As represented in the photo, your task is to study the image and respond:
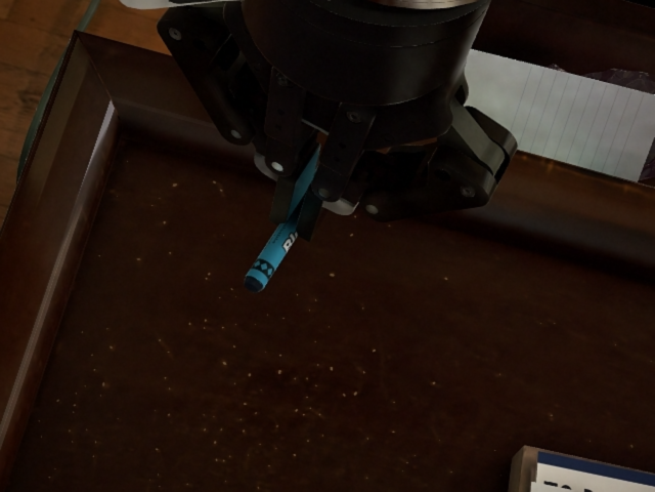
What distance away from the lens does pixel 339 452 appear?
21.90 inches

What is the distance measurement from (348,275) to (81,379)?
12.6cm

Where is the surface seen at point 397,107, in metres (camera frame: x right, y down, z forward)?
(0.023, -0.045, 0.429)

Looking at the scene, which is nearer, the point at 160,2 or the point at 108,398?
the point at 160,2

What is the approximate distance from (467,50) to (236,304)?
0.687 feet

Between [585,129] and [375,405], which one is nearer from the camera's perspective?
[375,405]

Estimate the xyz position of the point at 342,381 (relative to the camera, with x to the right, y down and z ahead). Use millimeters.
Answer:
(6, 58, 570)

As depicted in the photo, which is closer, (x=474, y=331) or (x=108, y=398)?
(x=108, y=398)

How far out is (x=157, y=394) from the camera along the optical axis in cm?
55.5

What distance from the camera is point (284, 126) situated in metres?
0.457

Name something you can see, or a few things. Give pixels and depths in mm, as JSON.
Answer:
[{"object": "grey-brown rectangular block", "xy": [517, 480], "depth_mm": 547}, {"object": "blue cylinder", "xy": [259, 282], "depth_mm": 507}]

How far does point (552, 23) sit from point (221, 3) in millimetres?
329

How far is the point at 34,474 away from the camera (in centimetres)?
53.2

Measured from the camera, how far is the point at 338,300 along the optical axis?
0.586 metres

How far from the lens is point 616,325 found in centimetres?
60.3

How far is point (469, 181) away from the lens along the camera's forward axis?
438 mm

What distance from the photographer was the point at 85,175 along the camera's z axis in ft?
1.877
